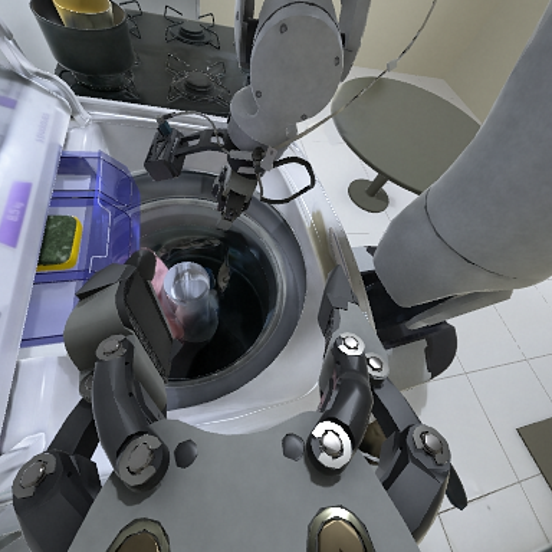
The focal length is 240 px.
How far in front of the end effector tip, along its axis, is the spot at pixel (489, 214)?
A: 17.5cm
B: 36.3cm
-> A
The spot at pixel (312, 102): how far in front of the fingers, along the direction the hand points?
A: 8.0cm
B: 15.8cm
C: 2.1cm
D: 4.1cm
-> B
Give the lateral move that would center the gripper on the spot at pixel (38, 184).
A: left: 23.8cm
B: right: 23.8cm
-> A
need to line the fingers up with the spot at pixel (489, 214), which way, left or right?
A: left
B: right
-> B
